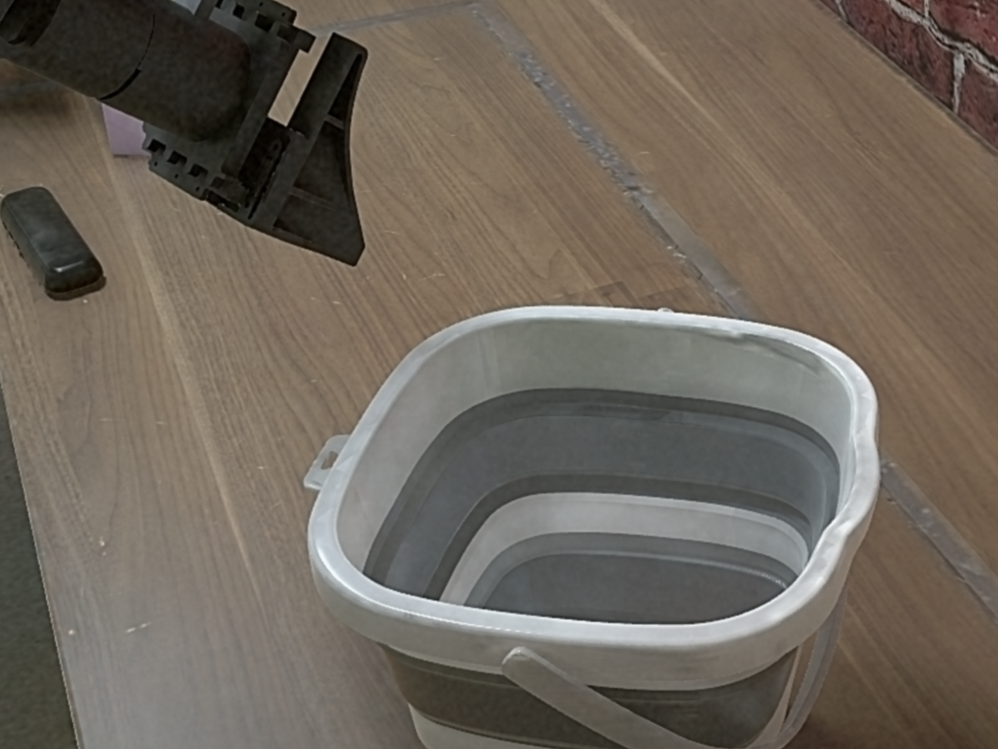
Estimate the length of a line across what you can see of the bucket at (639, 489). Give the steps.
Actual size ~ 24.8 cm
Opposite edges: (308, 537), (839, 631)
Size in the image = sqrt((839 - 308)**2 + (631 - 537)**2) = 539 px
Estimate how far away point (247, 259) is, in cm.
140.1
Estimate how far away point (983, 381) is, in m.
1.254
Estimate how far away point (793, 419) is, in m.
0.952
